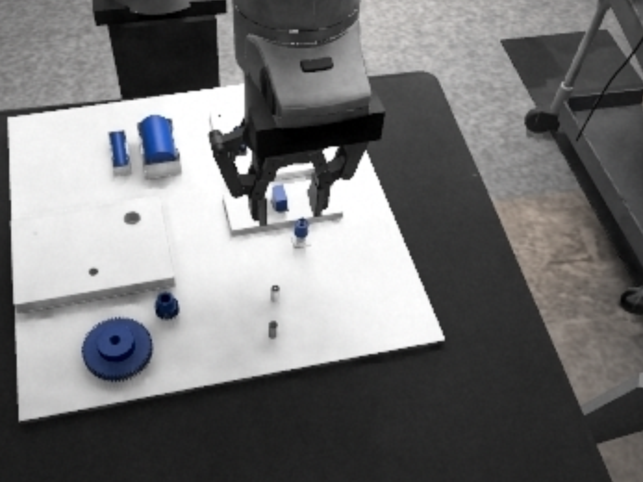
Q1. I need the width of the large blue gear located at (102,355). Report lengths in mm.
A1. I'd put it at 63 mm.

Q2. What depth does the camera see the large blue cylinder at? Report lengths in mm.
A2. The depth is 760 mm.

